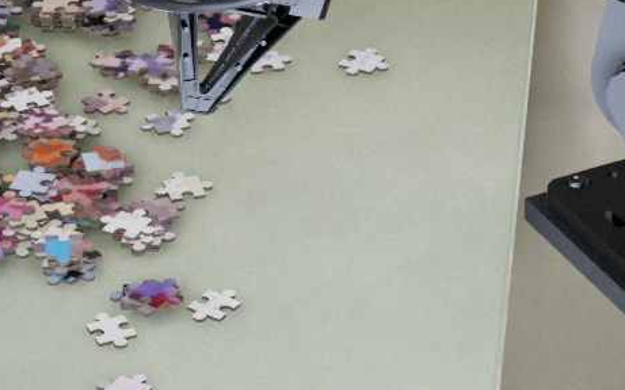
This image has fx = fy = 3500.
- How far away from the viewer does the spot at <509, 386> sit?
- About 2.68 meters.
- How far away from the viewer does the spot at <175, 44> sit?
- About 1.65 meters.
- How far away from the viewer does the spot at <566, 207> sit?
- About 1.66 meters.
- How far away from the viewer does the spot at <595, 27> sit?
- About 2.50 meters.
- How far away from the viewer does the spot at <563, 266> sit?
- About 2.61 meters.
